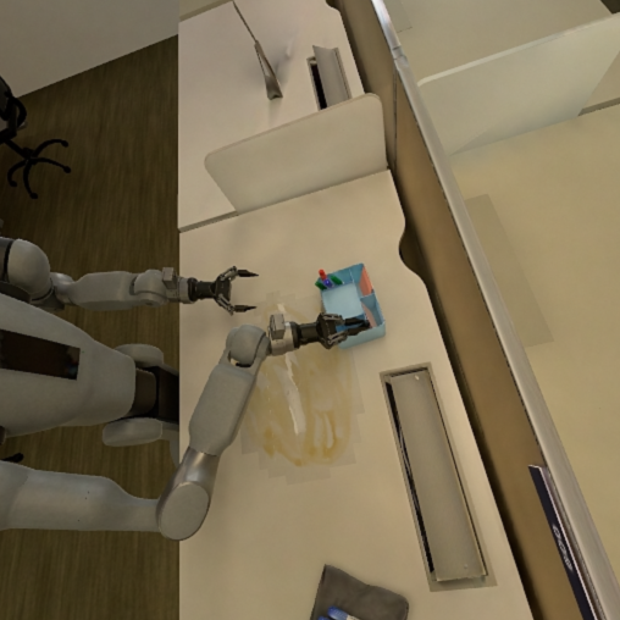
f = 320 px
Operator: Range to the cable hatch lid near (414, 397)?
Robot: 32 in
Operator: If you measured from the camera, would the grey cleaning cloth near (346, 592) or the navy number plate near (554, 520) be closer?
Robot: The navy number plate
Operator: How far back from the spot at (414, 554) is the spot at (76, 302) along the optical axis?
Robot: 11 in
